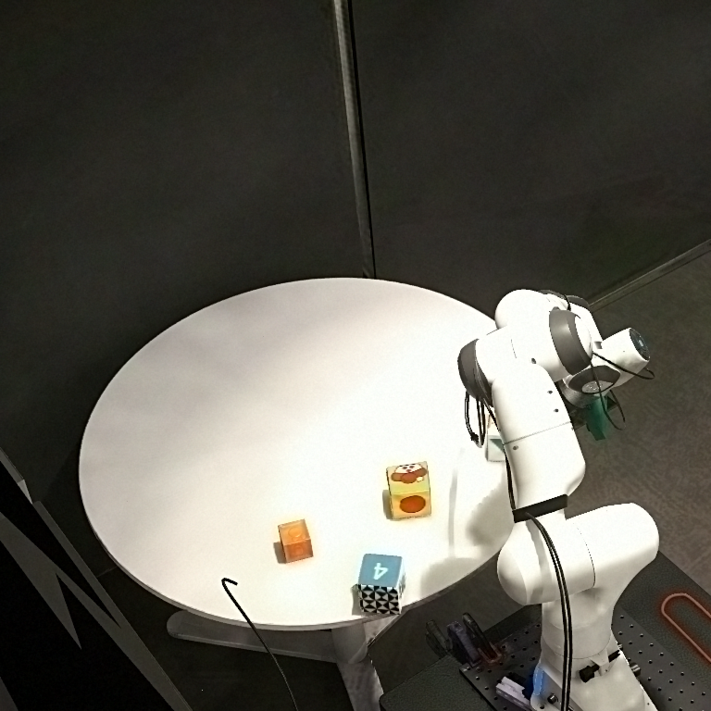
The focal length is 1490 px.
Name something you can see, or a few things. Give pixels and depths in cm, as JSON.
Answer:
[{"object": "small orange cube", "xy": [301, 542], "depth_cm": 282.0}, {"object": "multicolour cube", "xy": [405, 484], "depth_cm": 286.6}, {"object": "blue-topped patterned cube", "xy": [382, 576], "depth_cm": 270.2}]

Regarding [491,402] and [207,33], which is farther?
[207,33]

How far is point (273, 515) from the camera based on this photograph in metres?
2.942

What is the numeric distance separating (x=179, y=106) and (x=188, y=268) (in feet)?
1.389

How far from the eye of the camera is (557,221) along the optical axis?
4.143m

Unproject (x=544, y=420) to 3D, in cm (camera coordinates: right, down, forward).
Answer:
(28.5, 9.8, 224.6)

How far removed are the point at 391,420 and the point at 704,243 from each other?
187.2 centimetres

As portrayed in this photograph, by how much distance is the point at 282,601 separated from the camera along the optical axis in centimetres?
278.3

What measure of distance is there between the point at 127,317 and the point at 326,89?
69.1 centimetres

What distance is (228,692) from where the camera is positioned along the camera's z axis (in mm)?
3538

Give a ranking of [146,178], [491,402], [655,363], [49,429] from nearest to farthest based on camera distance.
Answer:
1. [491,402]
2. [146,178]
3. [49,429]
4. [655,363]

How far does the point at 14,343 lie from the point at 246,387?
1.740ft

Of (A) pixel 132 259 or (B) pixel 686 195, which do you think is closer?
(A) pixel 132 259

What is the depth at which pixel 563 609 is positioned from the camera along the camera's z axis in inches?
84.92

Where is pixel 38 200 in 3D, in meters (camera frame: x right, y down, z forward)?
(-0.663, -0.324, 3.116)

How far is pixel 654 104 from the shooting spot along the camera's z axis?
4109 mm

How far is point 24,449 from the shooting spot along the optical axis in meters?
3.474

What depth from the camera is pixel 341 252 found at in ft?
12.114
